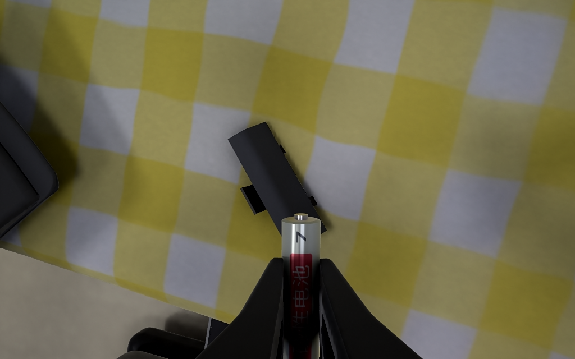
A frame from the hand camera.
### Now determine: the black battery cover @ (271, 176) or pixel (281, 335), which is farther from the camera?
The black battery cover @ (271, 176)

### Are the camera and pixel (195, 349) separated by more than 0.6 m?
Yes

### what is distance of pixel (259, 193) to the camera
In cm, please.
20.0 cm

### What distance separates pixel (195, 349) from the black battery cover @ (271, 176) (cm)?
66.7 cm

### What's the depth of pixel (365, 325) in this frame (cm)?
9.0 cm

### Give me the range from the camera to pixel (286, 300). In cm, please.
12.5 cm

